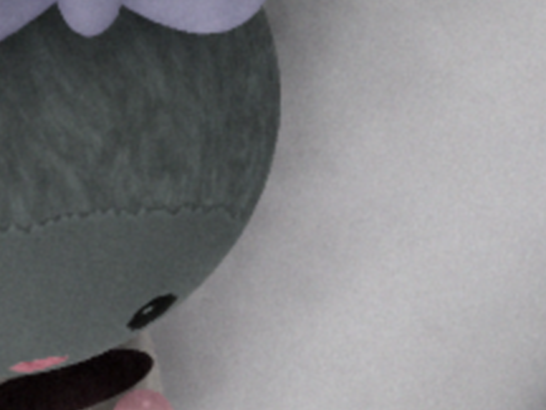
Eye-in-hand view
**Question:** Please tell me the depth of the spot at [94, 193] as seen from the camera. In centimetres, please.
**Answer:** 10.3 cm

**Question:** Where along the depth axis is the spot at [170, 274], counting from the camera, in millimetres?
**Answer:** 117 mm

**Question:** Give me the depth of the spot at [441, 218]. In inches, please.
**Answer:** 6.1 in

